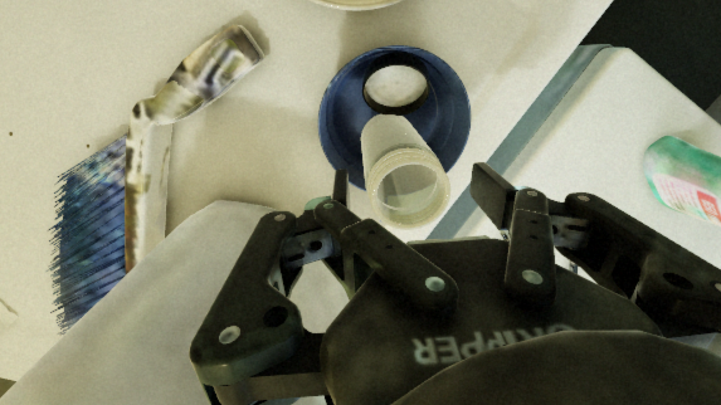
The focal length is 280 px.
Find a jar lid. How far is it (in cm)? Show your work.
Location: (409, 78)
Opposite edges: (362, 83), (430, 83)
Size in pixels = 430 - 362 = 68 px
True size ≈ 5.1 cm
Distance from the camera = focal length × true size / size in pixels = 280 × 5.1 / 68 = 21.0 cm
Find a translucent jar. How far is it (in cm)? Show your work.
Location: (402, 154)
Opposite edges: (366, 188), (433, 154)
Size in pixels = √((433 - 366)² + (188 - 154)²) = 75 px
True size ≈ 4.2 cm
Distance from the camera = focal length × true size / size in pixels = 280 × 4.2 / 75 = 15.7 cm
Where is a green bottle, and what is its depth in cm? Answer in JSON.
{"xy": [719, 199], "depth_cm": 30.2}
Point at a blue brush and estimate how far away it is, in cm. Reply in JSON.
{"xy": [115, 237], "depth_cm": 23.5}
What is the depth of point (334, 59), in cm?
22.5
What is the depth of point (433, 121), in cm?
24.7
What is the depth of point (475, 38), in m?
0.227
